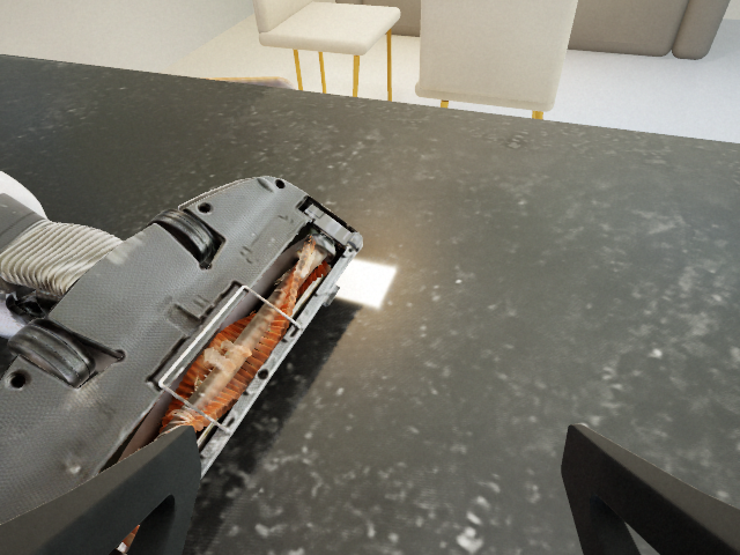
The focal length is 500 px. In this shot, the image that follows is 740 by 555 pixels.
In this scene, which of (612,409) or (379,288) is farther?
(379,288)

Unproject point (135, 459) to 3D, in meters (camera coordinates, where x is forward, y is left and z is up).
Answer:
(0.091, 0.043, -0.033)

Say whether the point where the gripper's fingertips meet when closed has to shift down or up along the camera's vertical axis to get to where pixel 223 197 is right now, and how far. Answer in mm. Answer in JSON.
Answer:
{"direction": "up", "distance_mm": 91}

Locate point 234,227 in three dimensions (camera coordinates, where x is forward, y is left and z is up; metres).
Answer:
(0.318, 0.087, 0.032)

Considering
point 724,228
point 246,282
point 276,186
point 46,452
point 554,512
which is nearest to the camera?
point 46,452

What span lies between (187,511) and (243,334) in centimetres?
19.7

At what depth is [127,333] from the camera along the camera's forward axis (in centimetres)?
25.7

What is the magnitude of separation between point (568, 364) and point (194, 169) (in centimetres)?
38.8

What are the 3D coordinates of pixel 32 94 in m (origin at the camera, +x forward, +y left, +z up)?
(0.649, 0.439, 0.238)

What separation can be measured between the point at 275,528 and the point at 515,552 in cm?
11.7

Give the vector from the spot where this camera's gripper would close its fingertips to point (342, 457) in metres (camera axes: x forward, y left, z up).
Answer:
(0.161, 0.017, -0.061)

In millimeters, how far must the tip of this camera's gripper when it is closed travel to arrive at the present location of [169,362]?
182

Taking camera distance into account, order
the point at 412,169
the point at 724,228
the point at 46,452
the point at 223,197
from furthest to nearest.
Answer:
the point at 412,169
the point at 724,228
the point at 223,197
the point at 46,452

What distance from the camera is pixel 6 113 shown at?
60.9 cm

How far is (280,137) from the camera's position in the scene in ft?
1.77

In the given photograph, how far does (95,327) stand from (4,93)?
0.59m

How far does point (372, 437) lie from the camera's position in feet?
0.93

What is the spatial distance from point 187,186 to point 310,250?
0.657ft

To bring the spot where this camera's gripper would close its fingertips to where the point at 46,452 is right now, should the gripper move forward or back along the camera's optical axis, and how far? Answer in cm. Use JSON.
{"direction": "forward", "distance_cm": 10.6}

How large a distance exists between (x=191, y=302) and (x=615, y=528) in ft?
0.79

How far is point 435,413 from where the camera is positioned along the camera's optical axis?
0.958 ft

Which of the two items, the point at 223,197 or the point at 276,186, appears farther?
the point at 276,186

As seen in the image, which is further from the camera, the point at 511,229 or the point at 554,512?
the point at 511,229

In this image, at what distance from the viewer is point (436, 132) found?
0.53 m

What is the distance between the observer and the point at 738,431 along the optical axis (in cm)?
27.6

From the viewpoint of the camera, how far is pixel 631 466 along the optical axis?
0.282 ft

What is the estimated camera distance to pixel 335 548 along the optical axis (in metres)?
0.24
